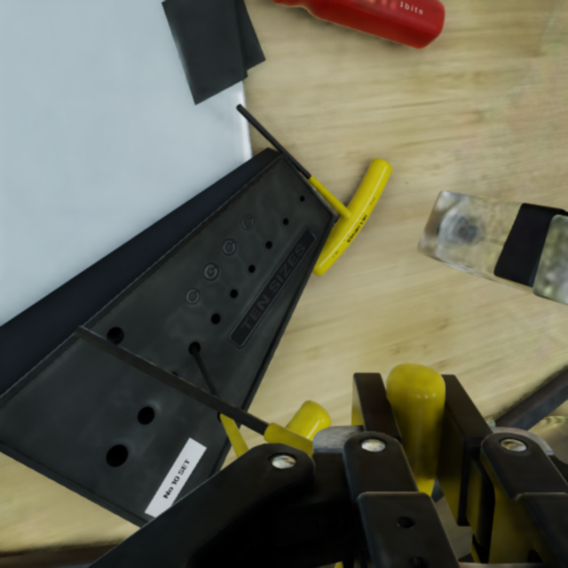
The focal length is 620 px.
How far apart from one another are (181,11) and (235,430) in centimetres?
20.1

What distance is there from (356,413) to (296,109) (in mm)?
232

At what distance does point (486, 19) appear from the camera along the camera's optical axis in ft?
1.296

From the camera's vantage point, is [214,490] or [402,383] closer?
[214,490]

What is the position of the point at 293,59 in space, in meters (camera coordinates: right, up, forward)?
(0.005, 0.123, 0.340)

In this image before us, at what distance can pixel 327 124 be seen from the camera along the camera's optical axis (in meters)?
0.360

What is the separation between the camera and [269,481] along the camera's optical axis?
111 millimetres

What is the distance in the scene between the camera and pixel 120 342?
292 millimetres

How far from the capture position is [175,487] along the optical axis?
0.318 m

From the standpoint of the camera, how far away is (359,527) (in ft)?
0.325

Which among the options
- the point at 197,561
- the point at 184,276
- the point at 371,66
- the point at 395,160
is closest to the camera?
the point at 197,561

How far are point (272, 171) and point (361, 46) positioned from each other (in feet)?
0.317

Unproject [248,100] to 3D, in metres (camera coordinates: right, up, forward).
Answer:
(-0.019, 0.099, 0.334)

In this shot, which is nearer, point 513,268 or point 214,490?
point 214,490

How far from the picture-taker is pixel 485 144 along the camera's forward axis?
0.420 meters

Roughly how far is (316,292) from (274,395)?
7.0cm

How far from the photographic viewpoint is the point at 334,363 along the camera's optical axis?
40.4cm
